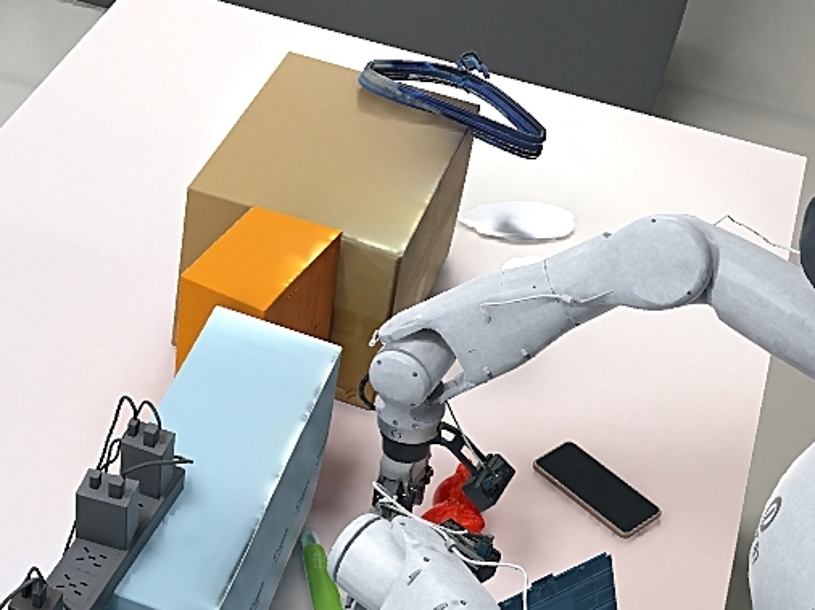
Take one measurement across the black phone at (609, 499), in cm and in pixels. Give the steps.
Physical span ≈ 16.0 cm
Edge pixels: (549, 452), (645, 527)
Apparent span = sqrt((645 - 549)^2 + (527 - 452)^2) = 122 px
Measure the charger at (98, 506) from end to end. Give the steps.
Physical span ≈ 6.8 cm
Edge pixels: (75, 500), (138, 517)
Apparent span = sqrt((138 - 75)^2 + (517 - 500)^2) = 65 px
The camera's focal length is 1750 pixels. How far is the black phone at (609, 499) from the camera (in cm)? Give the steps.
Depth = focal length * physical span / apparent span = 1750 * 16.0 / 122 = 229.5 cm
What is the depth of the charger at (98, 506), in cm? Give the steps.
Depth = focal length * physical span / apparent span = 1750 * 6.8 / 65 = 183.1 cm
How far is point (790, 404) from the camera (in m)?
3.60
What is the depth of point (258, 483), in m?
1.87
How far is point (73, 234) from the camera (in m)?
2.65
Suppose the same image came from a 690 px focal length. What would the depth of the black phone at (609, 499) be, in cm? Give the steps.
Depth = focal length * physical span / apparent span = 690 * 16.0 / 122 = 90.5 cm
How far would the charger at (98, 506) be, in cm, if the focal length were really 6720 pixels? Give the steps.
Depth = focal length * physical span / apparent span = 6720 * 6.8 / 65 = 703.0 cm
